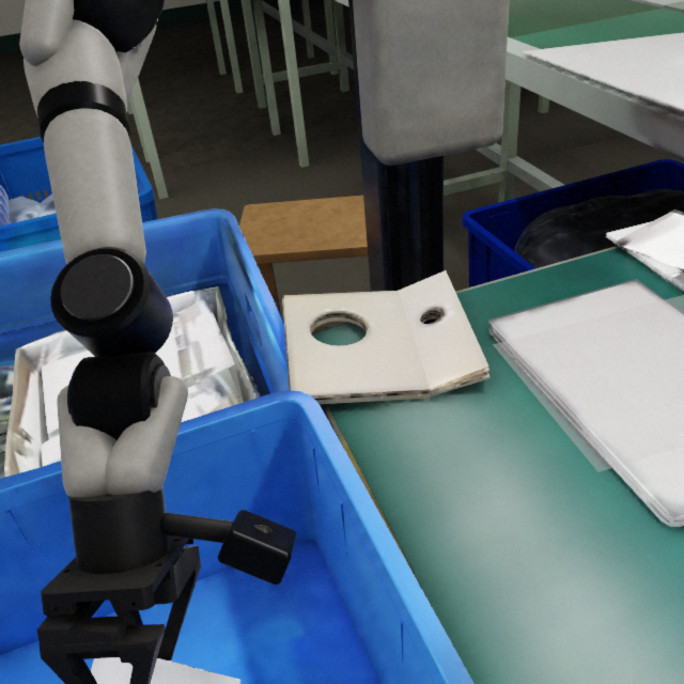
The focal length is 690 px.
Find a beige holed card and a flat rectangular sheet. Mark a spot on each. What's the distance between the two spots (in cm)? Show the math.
Beige holed card: pixel (312, 362), depth: about 62.0 cm
Flat rectangular sheet: pixel (577, 304), depth: about 66.8 cm
Difference across the image: about 25.9 cm
Depth difference = 66.8 - 62.0 = 4.8 cm
Straight-line distance = sqrt(difference across the image^2 + depth difference^2) = sqrt(25.9^2 + 4.8^2) = 26.3 cm
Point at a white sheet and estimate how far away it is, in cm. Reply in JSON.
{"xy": [606, 63], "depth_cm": 119.9}
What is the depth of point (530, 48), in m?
1.34
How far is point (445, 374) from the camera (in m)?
0.60
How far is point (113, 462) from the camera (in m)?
0.42
